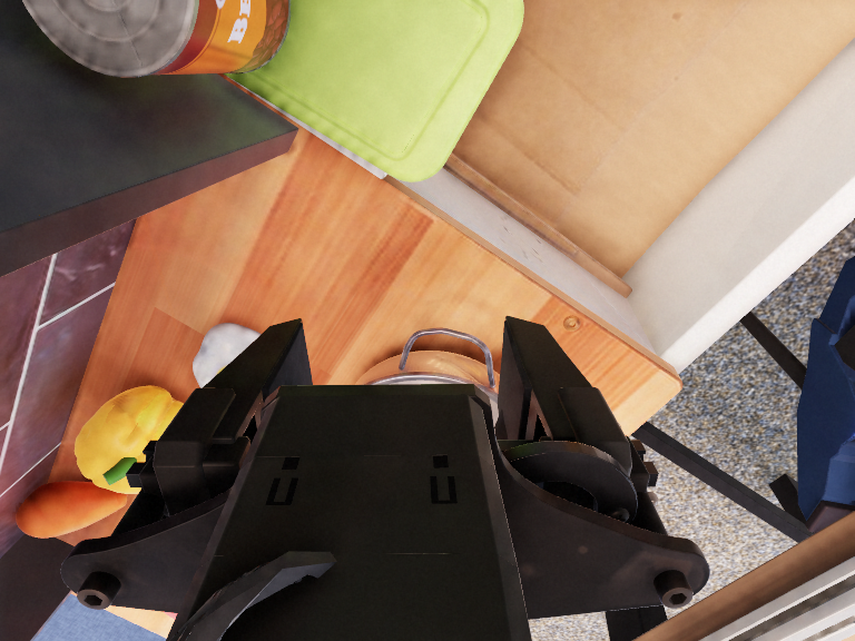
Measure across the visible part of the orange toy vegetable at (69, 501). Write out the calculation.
Actual size ≈ 2.9 cm
Endpoints: (64, 480), (77, 529)
Size in pixels = √((77 − 64)² + (529 − 480)²) = 51 px
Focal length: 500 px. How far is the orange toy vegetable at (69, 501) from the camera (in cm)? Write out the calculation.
Depth = focal length × actual size / size in pixels = 500 × 2.9 / 51 = 28.4 cm
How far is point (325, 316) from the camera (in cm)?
23.1
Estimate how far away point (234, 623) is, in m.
0.038
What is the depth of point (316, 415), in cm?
6.1
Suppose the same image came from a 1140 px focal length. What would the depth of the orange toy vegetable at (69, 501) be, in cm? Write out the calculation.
Depth = focal length × actual size / size in pixels = 1140 × 2.9 / 51 = 64.8 cm
